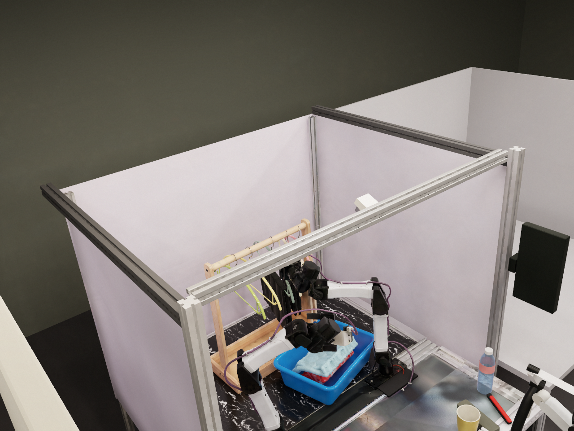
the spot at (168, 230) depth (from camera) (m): 2.42
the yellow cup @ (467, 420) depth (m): 2.09
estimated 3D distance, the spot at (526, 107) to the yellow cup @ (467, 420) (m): 1.98
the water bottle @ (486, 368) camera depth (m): 2.17
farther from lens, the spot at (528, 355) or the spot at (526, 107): spot at (526, 107)
